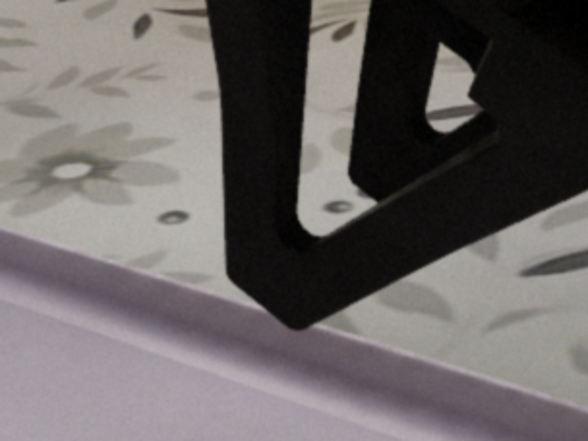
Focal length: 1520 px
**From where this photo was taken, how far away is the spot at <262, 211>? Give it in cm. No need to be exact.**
Roughly 21cm.

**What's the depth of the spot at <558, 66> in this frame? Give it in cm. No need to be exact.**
16cm from the camera.

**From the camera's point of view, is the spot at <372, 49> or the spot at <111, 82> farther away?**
The spot at <111, 82>, I'd say.

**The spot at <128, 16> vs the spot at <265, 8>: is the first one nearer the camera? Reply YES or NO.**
NO

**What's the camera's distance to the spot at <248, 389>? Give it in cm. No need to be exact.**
That's 33cm.

